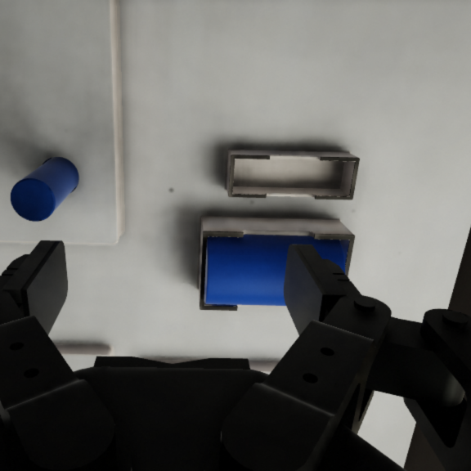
Verify: TCP axis passes within 5 centimetres of the surface at (444, 160). Yes or no? No.
Looking at the fingertips, which is closer: the blue cylinder near (36, 188) or the surface at (232, 314)? blue cylinder near (36, 188)
Is the surface at (132, 270) positioned less than 11 centimetres from the arm's fingertips? Yes or no? Yes.
Compute the depth of the surface at (444, 160) in camera coordinates. Measure in cm. 19.8
